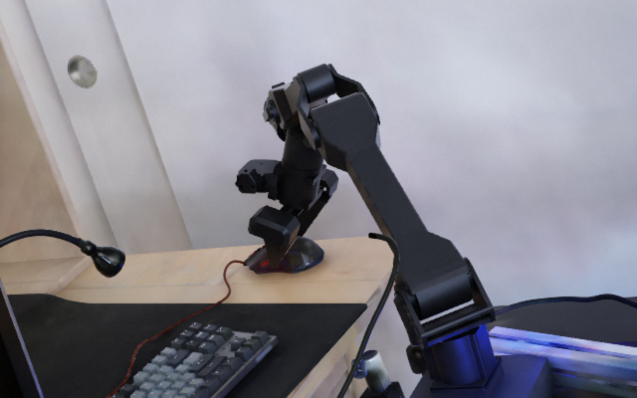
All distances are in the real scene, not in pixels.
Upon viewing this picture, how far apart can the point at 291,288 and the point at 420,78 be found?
49.0 cm

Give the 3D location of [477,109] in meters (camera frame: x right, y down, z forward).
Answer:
(0.252, -0.142, 2.354)

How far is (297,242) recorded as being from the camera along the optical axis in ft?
6.910

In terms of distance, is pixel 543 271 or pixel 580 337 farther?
pixel 543 271

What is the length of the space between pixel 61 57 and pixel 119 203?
304 mm

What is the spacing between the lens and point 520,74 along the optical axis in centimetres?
229.4

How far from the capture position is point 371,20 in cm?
236.3

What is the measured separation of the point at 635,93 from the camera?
2226 mm

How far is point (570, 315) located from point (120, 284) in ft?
2.468

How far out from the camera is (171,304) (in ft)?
6.933

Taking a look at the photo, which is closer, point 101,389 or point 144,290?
point 101,389

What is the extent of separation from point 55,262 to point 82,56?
499 mm

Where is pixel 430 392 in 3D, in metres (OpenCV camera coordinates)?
(0.123, 0.212, 1.625)

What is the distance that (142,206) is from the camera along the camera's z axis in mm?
2822

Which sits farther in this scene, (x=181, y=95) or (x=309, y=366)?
(x=181, y=95)

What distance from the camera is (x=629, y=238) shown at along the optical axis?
7.681ft

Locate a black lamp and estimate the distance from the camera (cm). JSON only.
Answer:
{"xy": [109, 259], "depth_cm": 148.2}

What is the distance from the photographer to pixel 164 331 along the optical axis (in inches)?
79.67
